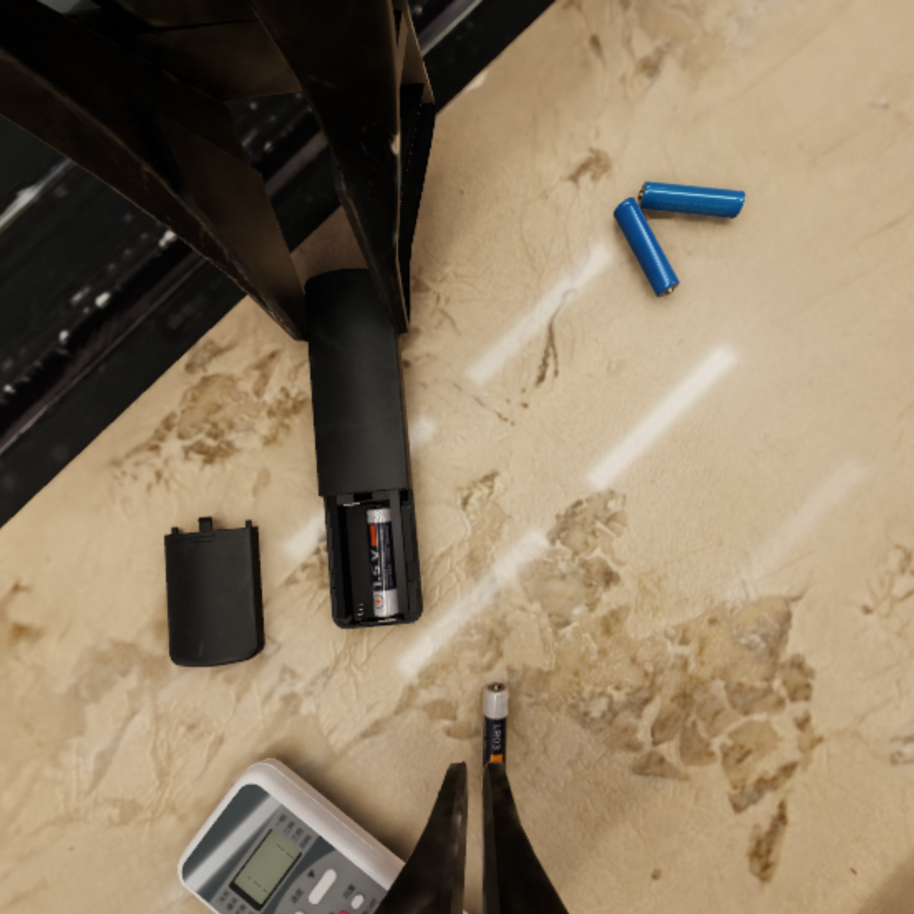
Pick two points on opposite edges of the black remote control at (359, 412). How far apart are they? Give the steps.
Actual size ≈ 15.2 cm
Edges: (347, 268), (377, 626)
Size in the image = √((377 - 347)² + (626 - 268)²) = 359 px
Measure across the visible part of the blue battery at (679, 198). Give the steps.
Actual size ≈ 4.4 cm
Edges: (638, 195), (742, 205)
Size in the image = √((742 - 638)² + (205 - 195)²) = 104 px
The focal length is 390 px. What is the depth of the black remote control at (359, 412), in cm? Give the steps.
Depth = focal length × actual size / size in the image = 390 × 15.2 / 359 = 16.5 cm
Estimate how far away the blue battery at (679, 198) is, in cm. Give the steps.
Depth = focal length × actual size / size in the image = 390 × 4.4 / 104 = 16.5 cm
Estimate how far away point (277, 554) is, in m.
0.17
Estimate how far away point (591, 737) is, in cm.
16.6
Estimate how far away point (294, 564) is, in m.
0.17
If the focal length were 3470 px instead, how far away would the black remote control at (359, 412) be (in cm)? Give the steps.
Depth = focal length × actual size / size in the image = 3470 × 15.2 / 359 = 146.9 cm
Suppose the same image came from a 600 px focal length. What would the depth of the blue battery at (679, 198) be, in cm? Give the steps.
Depth = focal length × actual size / size in the image = 600 × 4.4 / 104 = 25.4 cm
